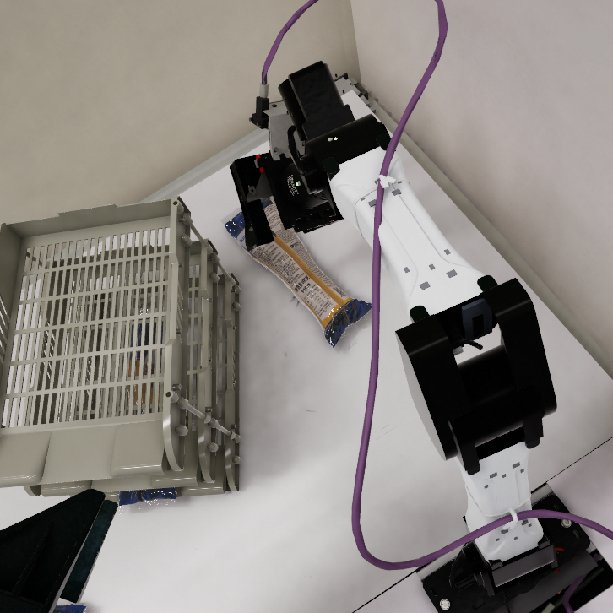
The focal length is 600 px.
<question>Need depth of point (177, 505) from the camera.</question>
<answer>843 millimeters.</answer>
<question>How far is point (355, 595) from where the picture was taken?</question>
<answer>759 millimeters.</answer>
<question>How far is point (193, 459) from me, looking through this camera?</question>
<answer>740 millimeters.</answer>
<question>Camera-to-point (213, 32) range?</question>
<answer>884 millimeters.</answer>
